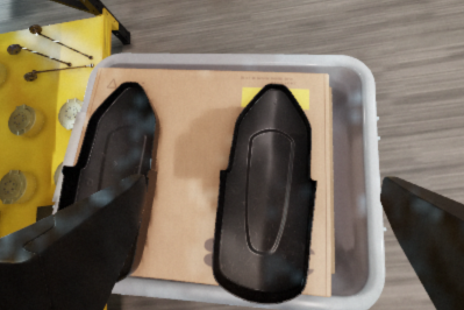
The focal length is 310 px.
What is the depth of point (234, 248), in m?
0.456
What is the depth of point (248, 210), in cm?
47.3
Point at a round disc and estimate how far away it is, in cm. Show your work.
Pixel: (11, 187)
Endpoints: (16, 170), (16, 203)
Apparent span = 203 − 170 = 33 px
True span ≈ 9.6 cm
Distance from the camera = focal length × true span / apparent span = 310 × 9.6 / 33 = 90.2 cm
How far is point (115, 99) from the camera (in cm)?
55.6
